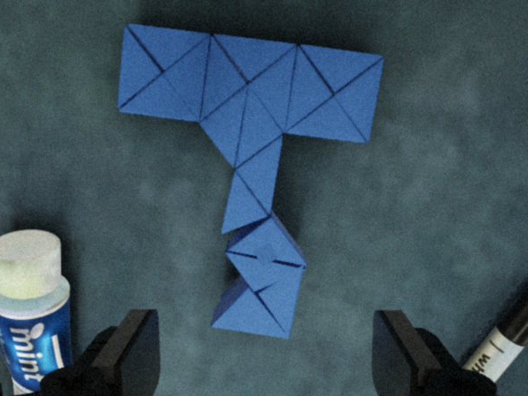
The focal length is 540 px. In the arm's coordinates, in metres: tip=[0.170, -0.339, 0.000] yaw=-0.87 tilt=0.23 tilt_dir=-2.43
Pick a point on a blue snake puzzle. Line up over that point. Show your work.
Blue snake puzzle: at (322, 108)
Spot straight below the gripper: (264, 231)
Gap right in the image ≈ 0.022 m
Gap up in the image ≈ 0.047 m
Image right, in the arm's axes = (cos(yaw), sin(yaw)) = (cos(-0.87), sin(-0.87)) = (0.645, -0.764)
Image up, in the arm's axes = (-sin(yaw), cos(yaw)) = (0.764, 0.645)
Move = gap right × image right + gap up × image up = 0.022 × (0.645, -0.764) + 0.047 × (0.764, 0.645) = (0.050, 0.014) m
New position = tip + move = (0.170, -0.339) + (0.050, 0.014) = (0.220, -0.325) m
Length of the move = √(0.050² + 0.014²) = 0.052 m
Lined up already (within 0.02 m)? 0.052 ≥ 0.02, so no
